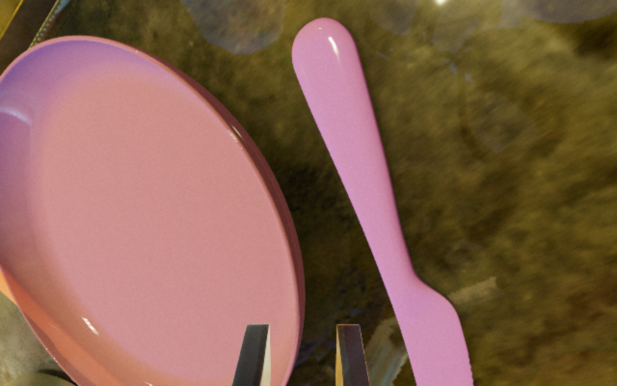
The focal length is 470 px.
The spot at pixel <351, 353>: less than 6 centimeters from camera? no
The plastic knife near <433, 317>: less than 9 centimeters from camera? no
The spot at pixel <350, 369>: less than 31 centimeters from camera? yes
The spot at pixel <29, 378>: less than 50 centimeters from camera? yes
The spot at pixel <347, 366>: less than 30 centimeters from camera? yes
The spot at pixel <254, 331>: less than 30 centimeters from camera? yes
